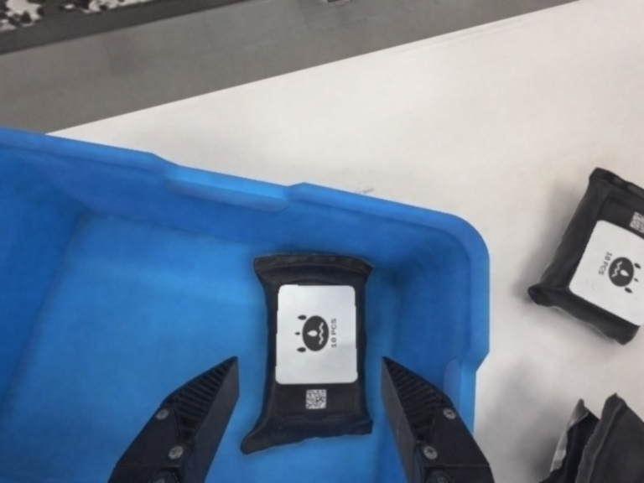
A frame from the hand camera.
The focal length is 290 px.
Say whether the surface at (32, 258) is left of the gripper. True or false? True.
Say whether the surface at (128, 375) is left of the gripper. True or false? True.
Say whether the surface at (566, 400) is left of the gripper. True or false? False.
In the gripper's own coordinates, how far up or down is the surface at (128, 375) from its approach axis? 23 mm down.
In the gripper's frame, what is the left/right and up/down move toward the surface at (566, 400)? 197 mm right / 50 mm down.
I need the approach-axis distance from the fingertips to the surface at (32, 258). 27 mm.
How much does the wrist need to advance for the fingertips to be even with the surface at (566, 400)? 27 mm.
